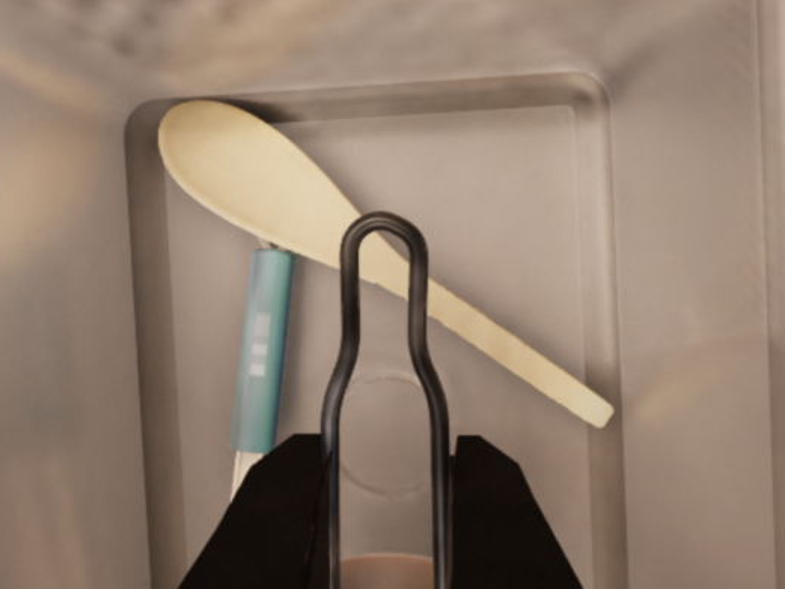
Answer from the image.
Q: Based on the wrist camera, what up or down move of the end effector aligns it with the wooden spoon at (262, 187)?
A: up 20 mm
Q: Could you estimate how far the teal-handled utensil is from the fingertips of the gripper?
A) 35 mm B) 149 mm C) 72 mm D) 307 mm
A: C)
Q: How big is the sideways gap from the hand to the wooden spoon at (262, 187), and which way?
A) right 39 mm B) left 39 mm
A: B)
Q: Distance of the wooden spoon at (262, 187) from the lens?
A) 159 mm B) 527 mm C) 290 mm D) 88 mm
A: A)
